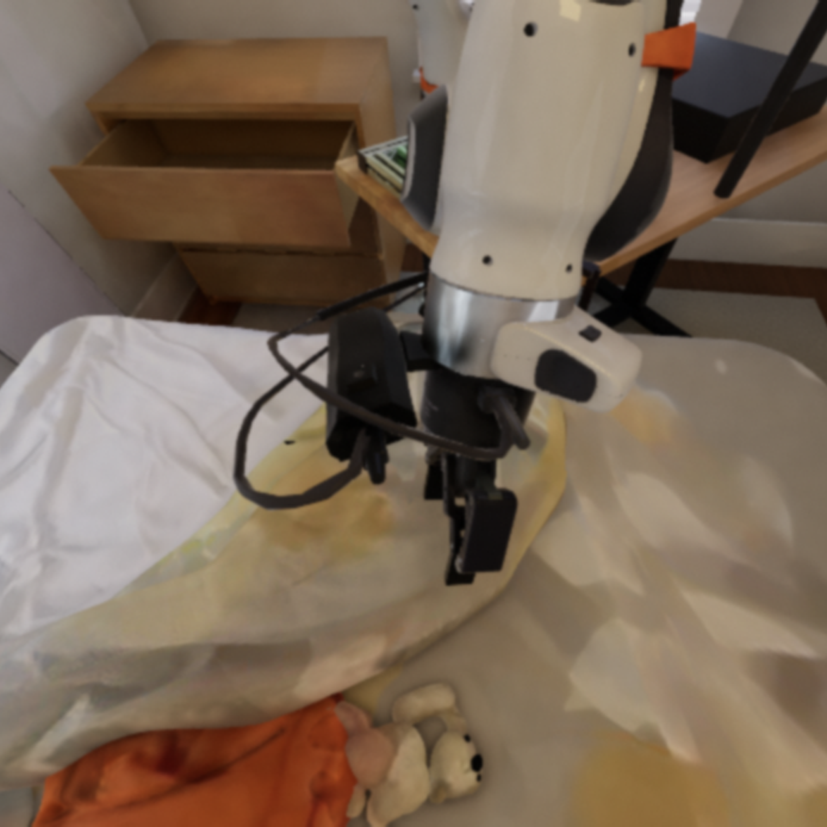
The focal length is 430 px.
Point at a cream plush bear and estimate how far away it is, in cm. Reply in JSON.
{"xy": [397, 748], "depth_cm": 43.8}
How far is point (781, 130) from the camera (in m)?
1.026
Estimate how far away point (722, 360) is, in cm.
71.8
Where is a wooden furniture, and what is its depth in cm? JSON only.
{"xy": [240, 271], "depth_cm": 169.4}
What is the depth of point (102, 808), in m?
0.364
